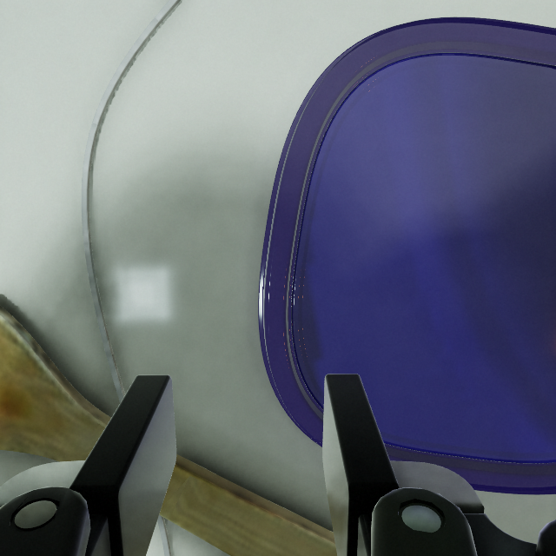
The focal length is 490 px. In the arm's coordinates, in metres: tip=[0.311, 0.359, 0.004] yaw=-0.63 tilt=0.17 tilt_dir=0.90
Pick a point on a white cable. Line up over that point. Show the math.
White cable: at (89, 156)
Where the gripper would land: (260, 336)
Offset right in the picture ~ -0.063 m
Offset up in the picture ~ 0.066 m
Picture right, in the arm's axes = (cos(yaw), sin(yaw)) = (cos(-0.63), sin(-0.63)) = (0.808, -0.589)
Picture up, in the arm's axes = (-sin(yaw), cos(yaw)) = (0.589, 0.808)
Move = offset right * picture right + offset up * picture up = -0.063 * (0.808, -0.589) + 0.066 * (0.589, 0.808) = (-0.012, 0.090) m
Target = tip + move = (0.311, 0.359) + (-0.012, 0.090) = (0.299, 0.449) m
Distance to move = sqrt((-0.012)**2 + 0.090**2) = 0.091 m
Lined up already (within 0.02 m)? 0.091 >= 0.02, so no
